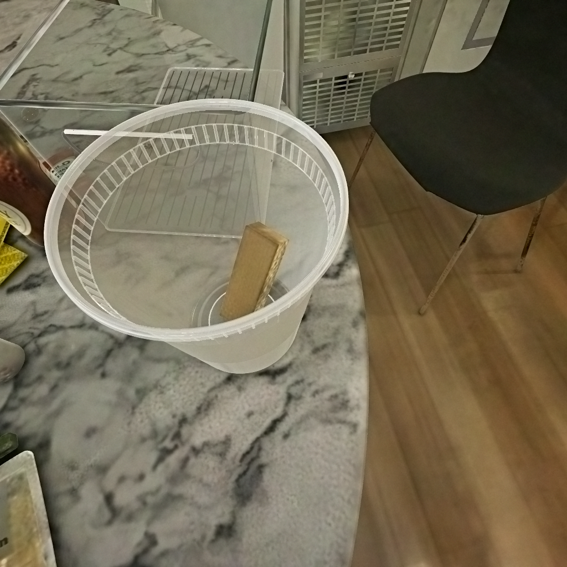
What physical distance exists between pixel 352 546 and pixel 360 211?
3.786ft

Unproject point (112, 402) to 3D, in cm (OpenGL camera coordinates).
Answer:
(-11.9, -8.3, -22.6)

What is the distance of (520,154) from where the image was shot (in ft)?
2.466

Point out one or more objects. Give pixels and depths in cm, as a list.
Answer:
- dark grey chair (456,140): 75.7 cm
- translucent plastic tub (149,256): 19.1 cm
- block (260,251): 20.2 cm

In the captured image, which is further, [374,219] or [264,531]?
[374,219]

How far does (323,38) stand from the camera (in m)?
1.011

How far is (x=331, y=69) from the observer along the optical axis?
1.093 metres

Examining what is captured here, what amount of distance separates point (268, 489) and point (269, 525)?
0.018 meters

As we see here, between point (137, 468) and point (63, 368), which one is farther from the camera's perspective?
point (63, 368)

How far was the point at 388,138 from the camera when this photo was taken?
2.525ft

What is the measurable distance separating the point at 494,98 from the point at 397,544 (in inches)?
44.56

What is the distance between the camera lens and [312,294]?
260 millimetres

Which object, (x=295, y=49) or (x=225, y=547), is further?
(x=295, y=49)

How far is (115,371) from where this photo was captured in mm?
236

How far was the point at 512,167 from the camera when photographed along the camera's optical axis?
72.2cm

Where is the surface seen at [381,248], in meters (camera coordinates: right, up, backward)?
(0.347, 0.123, -1.155)

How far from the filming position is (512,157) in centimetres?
74.4

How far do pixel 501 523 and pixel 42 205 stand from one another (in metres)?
1.106
